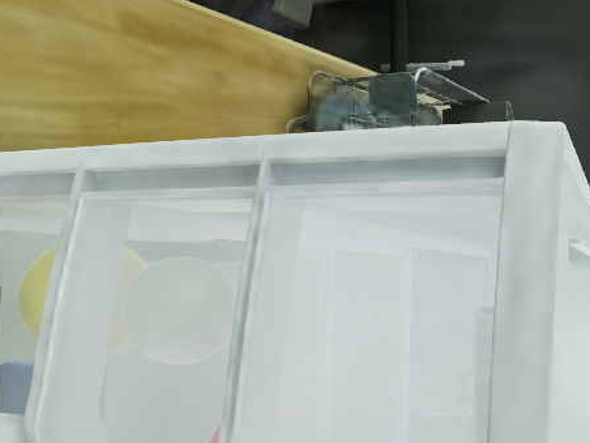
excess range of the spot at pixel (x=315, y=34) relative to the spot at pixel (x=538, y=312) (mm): 1184
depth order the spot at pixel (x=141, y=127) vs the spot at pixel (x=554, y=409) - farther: spot at pixel (x=141, y=127)
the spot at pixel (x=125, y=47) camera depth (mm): 415
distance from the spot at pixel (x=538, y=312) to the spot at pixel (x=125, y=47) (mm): 366
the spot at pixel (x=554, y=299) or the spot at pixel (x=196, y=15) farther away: spot at pixel (x=196, y=15)
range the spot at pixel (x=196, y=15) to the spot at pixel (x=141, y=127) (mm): 112
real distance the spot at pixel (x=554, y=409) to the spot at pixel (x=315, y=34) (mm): 1259
